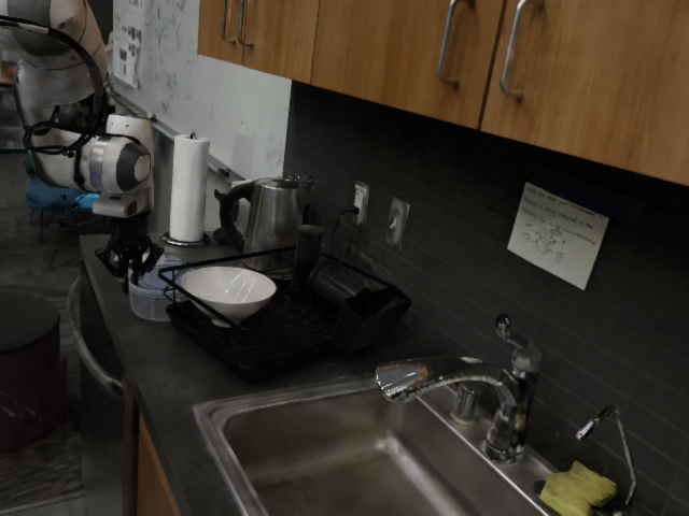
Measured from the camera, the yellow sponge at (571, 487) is 0.861 m away.
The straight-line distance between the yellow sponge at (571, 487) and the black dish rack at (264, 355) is 0.568 m.
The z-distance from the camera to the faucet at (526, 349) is 0.890 m.
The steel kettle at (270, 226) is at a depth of 1.488 m.
